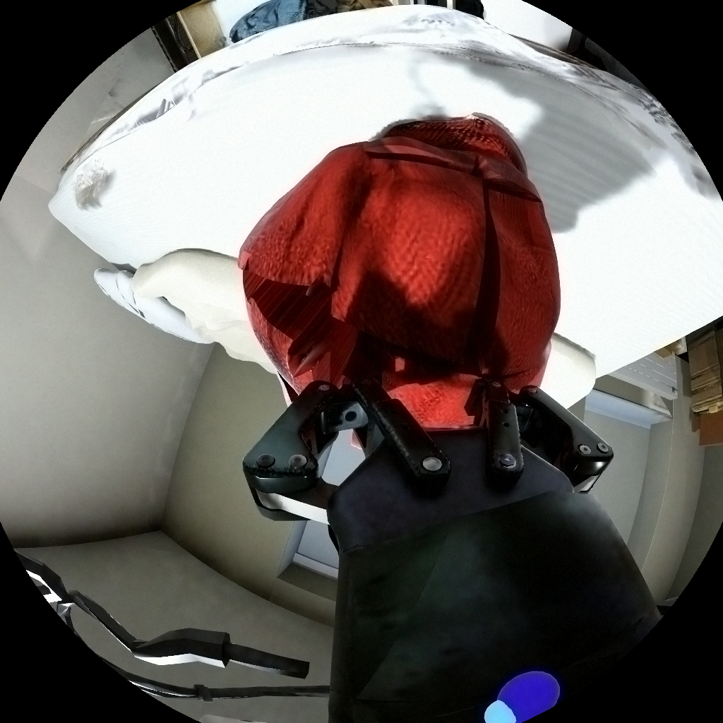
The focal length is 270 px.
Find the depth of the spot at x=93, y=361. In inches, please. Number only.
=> 37.4
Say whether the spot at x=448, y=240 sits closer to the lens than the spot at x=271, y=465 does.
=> no
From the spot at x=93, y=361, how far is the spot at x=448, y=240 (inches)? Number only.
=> 66.6
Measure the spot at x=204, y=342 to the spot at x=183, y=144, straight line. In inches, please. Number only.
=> 44.7
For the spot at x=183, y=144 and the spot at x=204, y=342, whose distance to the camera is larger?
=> spot at x=204, y=342
